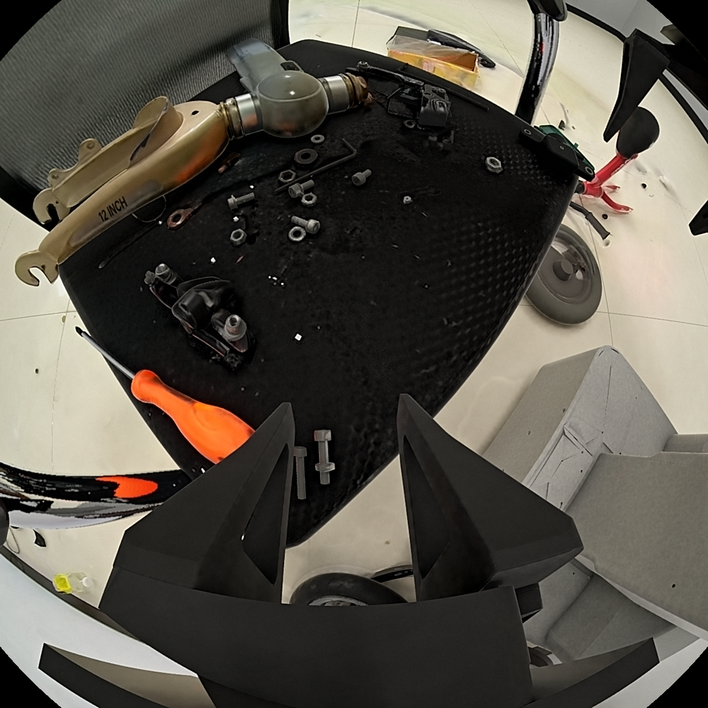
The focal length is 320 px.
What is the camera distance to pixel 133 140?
0.20 meters

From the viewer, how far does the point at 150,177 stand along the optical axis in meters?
0.18

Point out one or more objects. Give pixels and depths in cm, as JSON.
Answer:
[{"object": "long silver bolt", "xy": [324, 435], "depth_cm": 18.0}, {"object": "fork assembly", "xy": [184, 129], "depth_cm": 17.9}, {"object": "orange screwdriver", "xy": [219, 426], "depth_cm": 16.7}, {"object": "black caliper bracket", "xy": [192, 307], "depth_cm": 17.0}]

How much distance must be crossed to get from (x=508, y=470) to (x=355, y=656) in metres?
0.50

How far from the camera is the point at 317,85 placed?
0.660 ft

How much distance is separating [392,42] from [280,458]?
1413 mm

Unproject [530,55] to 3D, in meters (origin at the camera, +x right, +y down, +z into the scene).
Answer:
(0.176, -0.298, 0.178)

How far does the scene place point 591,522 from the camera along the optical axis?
1.015ft

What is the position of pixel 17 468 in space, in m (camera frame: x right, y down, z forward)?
(-0.135, 0.046, 0.068)

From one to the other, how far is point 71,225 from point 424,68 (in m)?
1.26

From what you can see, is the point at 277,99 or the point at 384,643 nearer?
the point at 384,643

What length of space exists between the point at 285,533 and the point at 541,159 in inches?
13.57

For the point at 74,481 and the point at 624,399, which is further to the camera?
the point at 624,399

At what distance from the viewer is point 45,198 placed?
187 mm

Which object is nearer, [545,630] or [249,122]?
[249,122]

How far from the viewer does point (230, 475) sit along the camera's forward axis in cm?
6.5

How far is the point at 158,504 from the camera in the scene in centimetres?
14.4

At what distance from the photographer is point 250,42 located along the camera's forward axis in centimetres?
26.1
